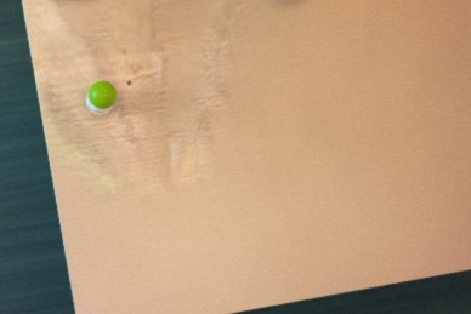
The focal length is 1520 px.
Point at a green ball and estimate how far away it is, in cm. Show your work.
Pixel: (108, 92)
Opposite edges: (92, 105), (112, 84)
Span in the image = sqrt((112 - 92)^2 + (105 - 84)^2) = 29 px
Physical span ≈ 6.2 cm
Depth = focal length * physical span / span in the image = 1520 * 6.2 / 29 = 325.0 cm
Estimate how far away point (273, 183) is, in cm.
337.7
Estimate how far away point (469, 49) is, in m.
3.48
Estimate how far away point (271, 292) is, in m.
3.34
